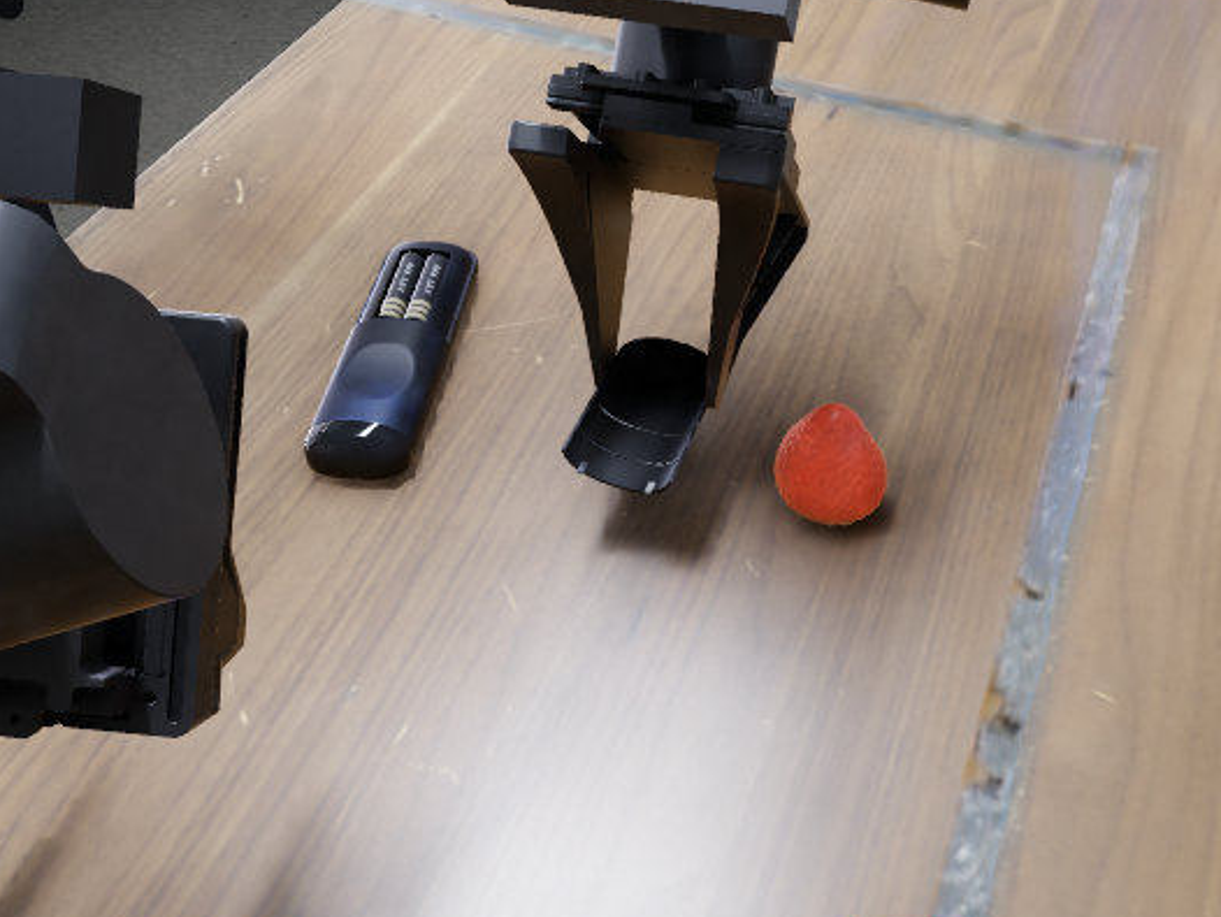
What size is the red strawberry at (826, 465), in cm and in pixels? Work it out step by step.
Actual size ~ 4.3 cm
Opposite edges: (798, 422), (861, 517)
Apparent size = sqrt((861 - 798)**2 + (517 - 422)**2) = 114 px
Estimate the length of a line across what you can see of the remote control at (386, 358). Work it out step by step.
Actual size ~ 4.2 cm
Opposite edges: (345, 342), (440, 380)
Apparent size = sqrt((440 - 345)**2 + (380 - 342)**2) = 102 px
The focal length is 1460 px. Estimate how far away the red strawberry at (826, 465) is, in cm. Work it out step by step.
Distance from the camera = focal length * actual size / apparent size = 1460 * 4.3 / 114 = 55.1 cm
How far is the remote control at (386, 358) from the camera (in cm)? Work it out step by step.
Distance from the camera = focal length * actual size / apparent size = 1460 * 4.2 / 102 = 60.1 cm
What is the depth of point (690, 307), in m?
0.655
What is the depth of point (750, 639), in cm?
52.0
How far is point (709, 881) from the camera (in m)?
0.452
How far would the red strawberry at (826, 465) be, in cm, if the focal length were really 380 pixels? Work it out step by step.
Distance from the camera = focal length * actual size / apparent size = 380 * 4.3 / 114 = 14.3 cm
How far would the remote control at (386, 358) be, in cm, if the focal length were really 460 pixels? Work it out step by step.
Distance from the camera = focal length * actual size / apparent size = 460 * 4.2 / 102 = 18.9 cm
